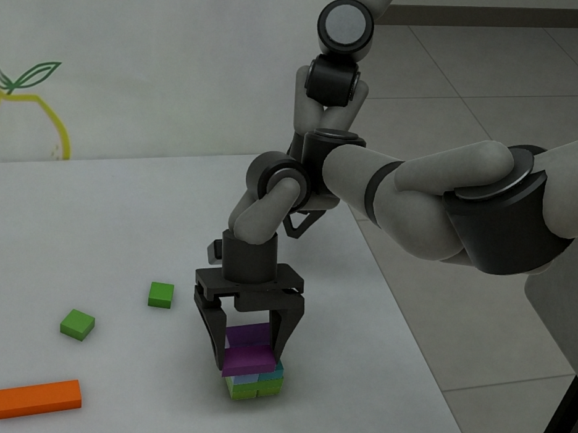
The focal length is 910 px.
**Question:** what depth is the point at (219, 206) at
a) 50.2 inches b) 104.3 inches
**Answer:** a

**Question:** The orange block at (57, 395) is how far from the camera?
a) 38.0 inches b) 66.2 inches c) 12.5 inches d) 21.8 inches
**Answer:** a

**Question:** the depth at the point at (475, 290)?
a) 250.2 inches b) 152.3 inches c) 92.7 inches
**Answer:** c

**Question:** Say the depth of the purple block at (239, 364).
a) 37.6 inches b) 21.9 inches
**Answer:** a

